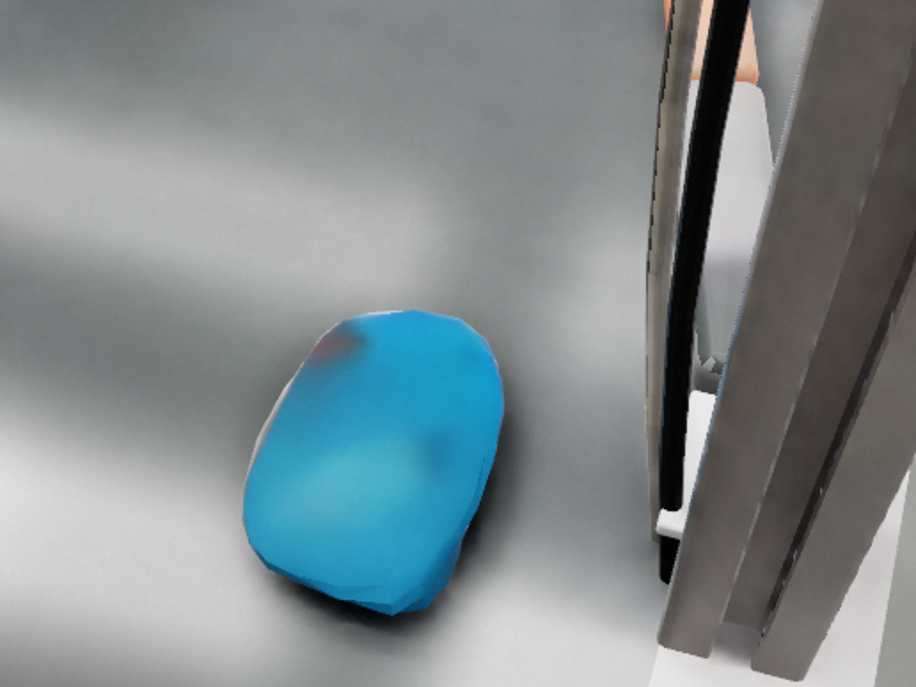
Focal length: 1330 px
The width of the blue sponge @ x=384, y=487 is 4.8 centimeters.
In camera coordinates, the blue sponge @ x=384, y=487 has a depth of 26.0 centimeters.
